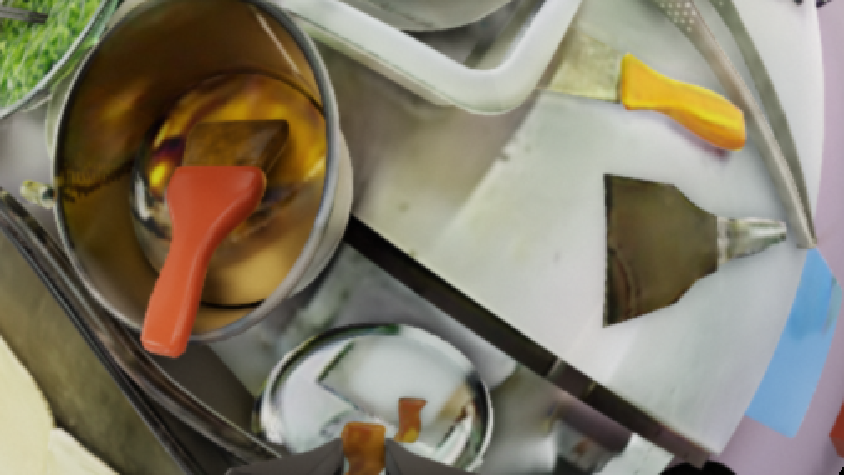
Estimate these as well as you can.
I want to know the distance between the gripper fingertips and the grey handled scraper at (671, 238). Use centimetres. 22.1
where's the pale flatbread at (15, 400) from the tool tip, lateral vertical and depth
Use centimetres. Count right and up and forward as positive. -26.1, -4.3, 2.5
